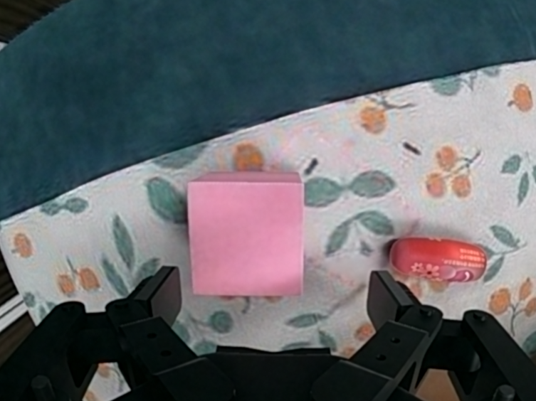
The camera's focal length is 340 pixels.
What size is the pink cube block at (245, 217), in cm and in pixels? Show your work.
Physical size ≈ 8.1 cm
Edge pixels: (245, 171), (245, 295)
Apparent size = 295 - 171 = 124 px
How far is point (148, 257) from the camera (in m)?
0.265
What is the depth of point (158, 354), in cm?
7.1
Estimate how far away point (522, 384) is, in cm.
6.2
